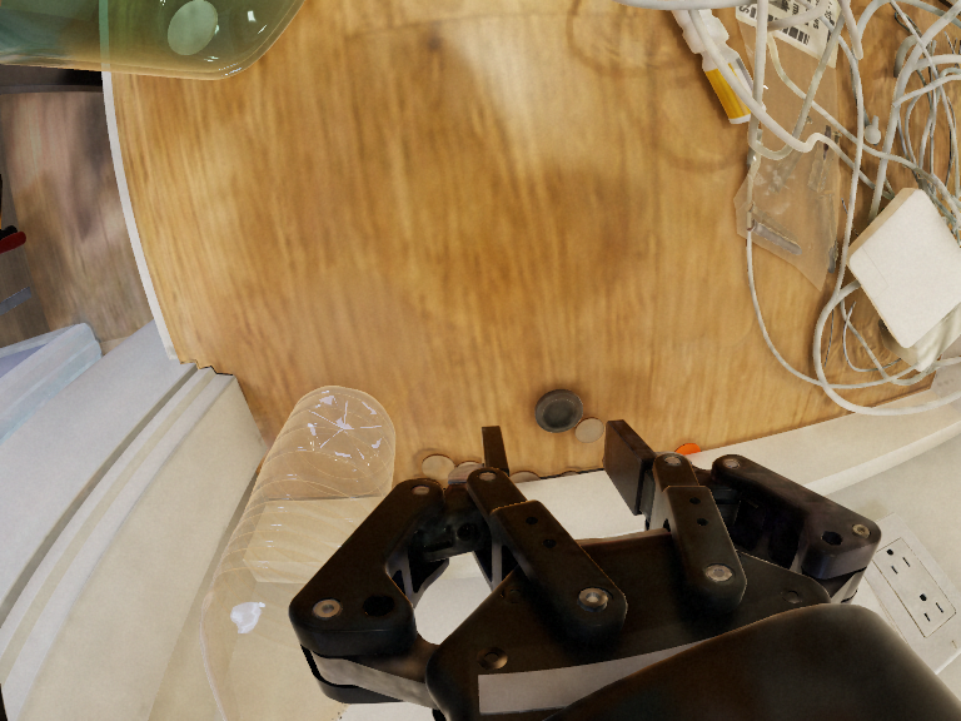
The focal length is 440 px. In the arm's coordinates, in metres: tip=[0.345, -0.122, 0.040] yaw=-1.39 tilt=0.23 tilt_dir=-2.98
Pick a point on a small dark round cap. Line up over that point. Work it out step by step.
Small dark round cap: pixel (554, 409)
Going straight down, the gripper lands at: (528, 363)
Error right in the image ≈ 0.015 m
Error up in the image ≈ -0.027 m
Image right, in the arm's axes = (cos(yaw), sin(yaw)) = (cos(-1.39), sin(-1.39)) = (0.180, -0.984)
Image up, in the arm's axes = (-sin(yaw), cos(yaw)) = (0.984, 0.180)
Move = error right × image right + error up × image up = 0.015 × (0.180, -0.984) + (-0.027) × (0.984, 0.180) = (-0.024, -0.020) m
Goal = tip + move = (0.345, -0.122) + (-0.024, -0.020) = (0.321, -0.142) m
Distance to move = √((-0.024)² + (-0.020)²) = 0.031 m
Already lined up (within 0.02 m)? 0.031 ≥ 0.02, so no
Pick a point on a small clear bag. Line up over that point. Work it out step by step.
Small clear bag: pixel (792, 183)
Going straight down, the gripper lands at: (528, 363)
Error right in the image ≈ 0.140 m
Error up in the image ≈ 0.106 m
Image right, in the arm's axes = (cos(yaw), sin(yaw)) = (cos(-1.39), sin(-1.39)) = (0.180, -0.984)
Image up, in the arm's axes = (-sin(yaw), cos(yaw)) = (0.984, 0.180)
Move = error right × image right + error up × image up = 0.140 × (0.180, -0.984) + 0.106 × (0.984, 0.180) = (0.130, -0.119) m
Goal = tip + move = (0.345, -0.122) + (0.130, -0.119) = (0.475, -0.241) m
Distance to move = √(0.130² + (-0.119)²) = 0.176 m
Already lined up (within 0.02 m)? 0.176 ≥ 0.02, so no
